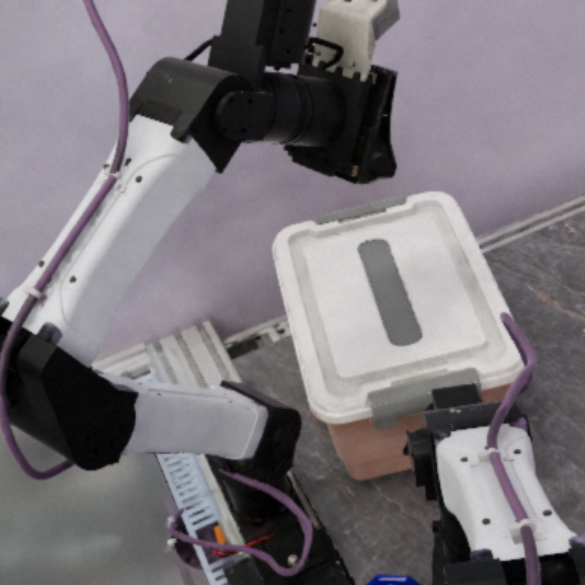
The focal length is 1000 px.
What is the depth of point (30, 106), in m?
1.01
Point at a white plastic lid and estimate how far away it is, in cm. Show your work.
Position in the image: (394, 282)
Opposite edges: (291, 331), (495, 280)
Apparent span = √((495 - 291)² + (331 - 280)²) = 210 px
Physical span ≈ 21.5 cm
Distance from the camera = focal length × physical span / apparent span = 1000 × 21.5 / 210 = 102.4 cm
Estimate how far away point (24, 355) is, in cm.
67.4
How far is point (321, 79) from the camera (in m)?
0.85
